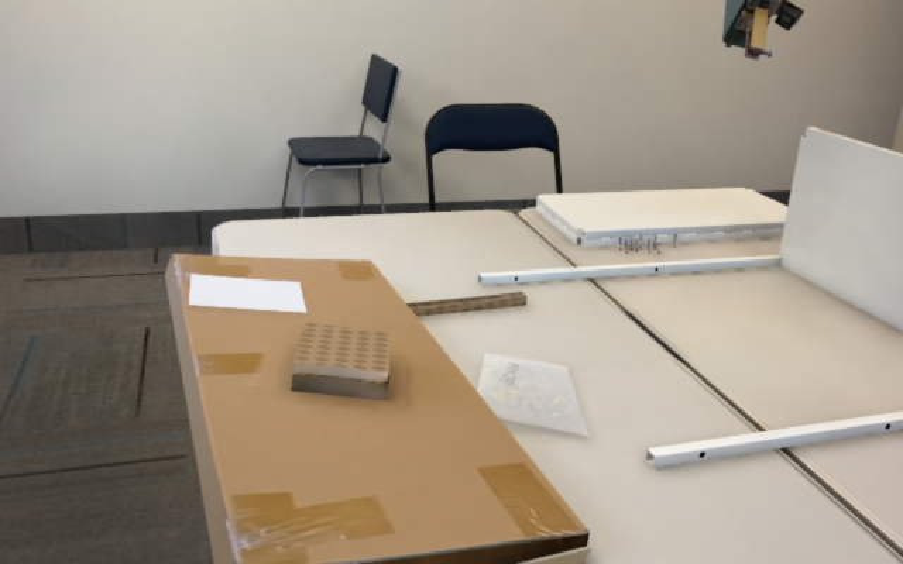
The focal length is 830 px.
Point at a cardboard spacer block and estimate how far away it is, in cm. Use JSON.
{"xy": [377, 392], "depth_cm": 88.0}
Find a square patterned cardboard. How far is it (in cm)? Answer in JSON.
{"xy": [373, 361], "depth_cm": 89.3}
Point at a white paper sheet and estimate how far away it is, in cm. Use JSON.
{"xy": [251, 289], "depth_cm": 111.9}
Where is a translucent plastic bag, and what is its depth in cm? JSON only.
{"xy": [560, 409], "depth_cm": 95.4}
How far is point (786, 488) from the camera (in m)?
0.859
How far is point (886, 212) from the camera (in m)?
1.245
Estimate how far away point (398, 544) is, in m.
0.670
